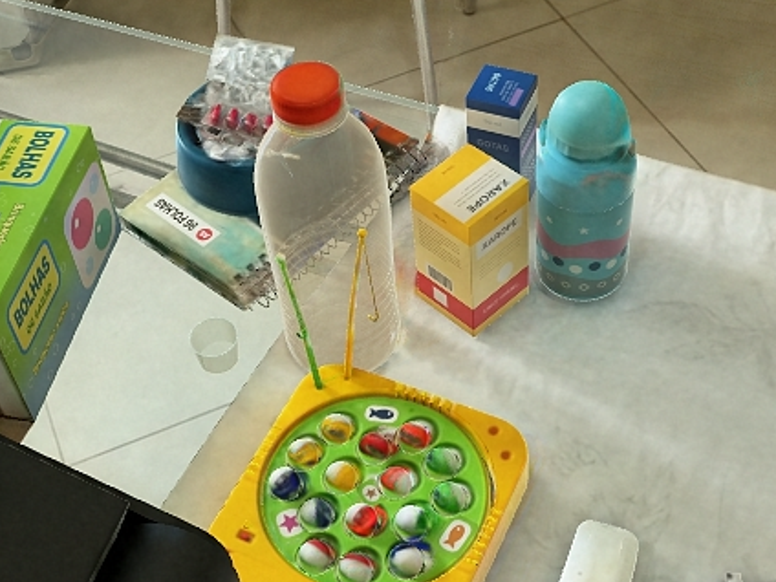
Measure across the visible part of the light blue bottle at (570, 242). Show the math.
Physical size ~ 6.3 cm
Edges: (536, 241), (629, 245)
Size in pixels = sqrt((629 - 536)**2 + (245 - 241)**2) = 93 px
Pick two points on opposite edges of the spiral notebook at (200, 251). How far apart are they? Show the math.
Physical size ~ 5.4 cm
Edges: (187, 272), (225, 214)
Size in pixels = sqrt((225 - 187)**2 + (272 - 214)**2) = 69 px
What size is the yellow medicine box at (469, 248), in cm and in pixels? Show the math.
Physical size ~ 13.4 cm
Edges: (469, 145), (469, 334)
Size in pixels = 334 - 145 = 189 px
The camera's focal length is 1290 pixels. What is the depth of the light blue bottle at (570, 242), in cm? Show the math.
Depth = focal length * physical size / size in pixels = 1290 * 6.3 / 93 = 87.4 cm
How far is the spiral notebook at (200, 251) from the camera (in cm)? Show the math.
Depth = focal length * physical size / size in pixels = 1290 * 5.4 / 69 = 101.0 cm
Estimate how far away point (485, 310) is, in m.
0.89
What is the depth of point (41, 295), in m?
0.89
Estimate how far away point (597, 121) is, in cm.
80.3
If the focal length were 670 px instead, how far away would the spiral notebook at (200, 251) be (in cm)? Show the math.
Depth = focal length * physical size / size in pixels = 670 * 5.4 / 69 = 52.4 cm
